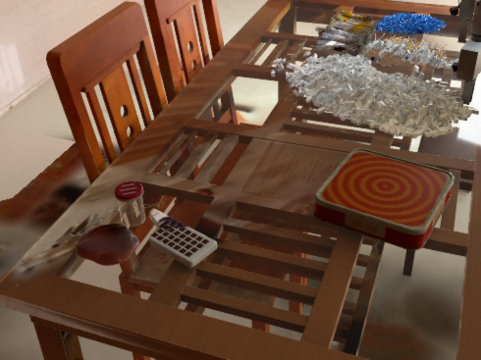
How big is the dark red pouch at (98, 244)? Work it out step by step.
Real size ≈ 12.6 cm
Edge pixels: (75, 244), (139, 244)
Size in pixels = 139 - 75 = 64 px
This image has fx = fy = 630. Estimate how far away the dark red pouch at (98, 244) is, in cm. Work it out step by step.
Depth = focal length * real size / size in pixels = 630 * 12.6 / 64 = 124.0 cm
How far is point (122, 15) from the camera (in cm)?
161.8
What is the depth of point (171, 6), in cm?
185.5
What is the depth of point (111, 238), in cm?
124.3
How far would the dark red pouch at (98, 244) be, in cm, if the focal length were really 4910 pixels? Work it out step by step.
Depth = focal length * real size / size in pixels = 4910 * 12.6 / 64 = 966.7 cm
